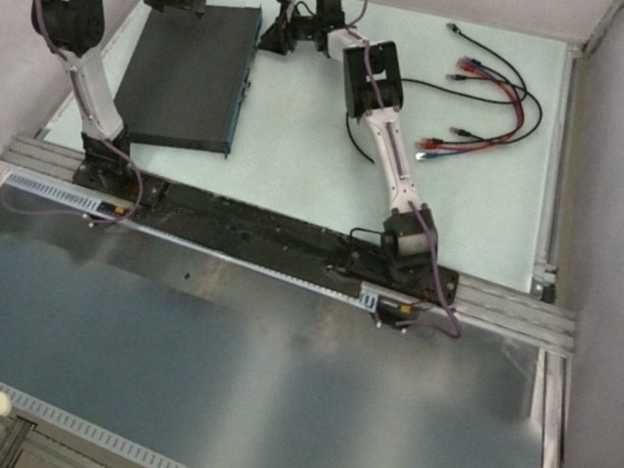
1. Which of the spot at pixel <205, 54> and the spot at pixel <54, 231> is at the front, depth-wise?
The spot at pixel <54, 231>.
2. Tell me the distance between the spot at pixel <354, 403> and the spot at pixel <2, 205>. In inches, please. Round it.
33 in.
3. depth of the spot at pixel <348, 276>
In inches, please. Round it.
39 in.
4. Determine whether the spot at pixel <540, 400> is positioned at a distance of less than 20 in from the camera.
Nope.
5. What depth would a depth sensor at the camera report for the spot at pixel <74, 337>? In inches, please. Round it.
36 in.
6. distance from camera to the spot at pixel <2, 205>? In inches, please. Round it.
40 in.
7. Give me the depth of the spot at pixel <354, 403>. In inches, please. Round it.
35 in.
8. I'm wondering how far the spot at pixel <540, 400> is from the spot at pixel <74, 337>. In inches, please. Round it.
32 in.
